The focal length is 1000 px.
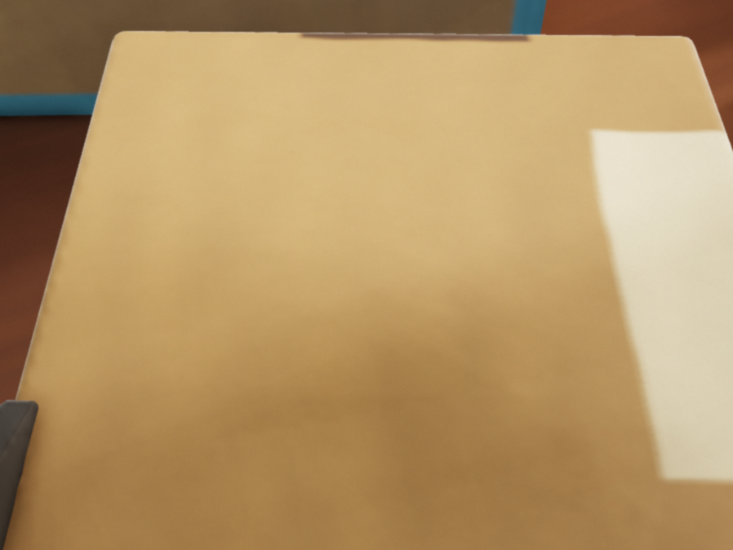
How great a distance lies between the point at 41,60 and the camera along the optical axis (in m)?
0.285

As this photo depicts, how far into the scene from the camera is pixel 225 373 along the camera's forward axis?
0.327 feet

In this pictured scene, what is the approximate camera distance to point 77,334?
10.3 cm

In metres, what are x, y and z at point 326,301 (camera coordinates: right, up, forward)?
(-0.004, -0.003, 0.106)

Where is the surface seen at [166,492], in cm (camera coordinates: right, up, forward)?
(-1.8, -2.0, 9.1)

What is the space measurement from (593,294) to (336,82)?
45mm

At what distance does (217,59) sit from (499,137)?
3.9 centimetres

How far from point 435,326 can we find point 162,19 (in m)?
0.198

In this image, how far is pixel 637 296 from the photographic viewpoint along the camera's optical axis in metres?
0.107

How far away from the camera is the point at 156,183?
0.117 meters

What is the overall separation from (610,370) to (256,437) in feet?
0.118

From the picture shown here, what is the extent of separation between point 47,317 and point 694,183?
0.247 ft

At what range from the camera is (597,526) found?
0.090m

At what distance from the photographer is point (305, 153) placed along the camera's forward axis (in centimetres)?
12.1

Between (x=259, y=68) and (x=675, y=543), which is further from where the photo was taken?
(x=259, y=68)

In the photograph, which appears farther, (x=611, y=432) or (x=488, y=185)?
(x=488, y=185)

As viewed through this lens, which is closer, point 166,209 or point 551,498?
point 551,498

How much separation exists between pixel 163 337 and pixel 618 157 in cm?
5.9

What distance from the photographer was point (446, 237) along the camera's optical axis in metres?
0.112

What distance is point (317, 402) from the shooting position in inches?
3.84

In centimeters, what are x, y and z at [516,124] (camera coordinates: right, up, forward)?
(1.9, 1.9, 12.5)
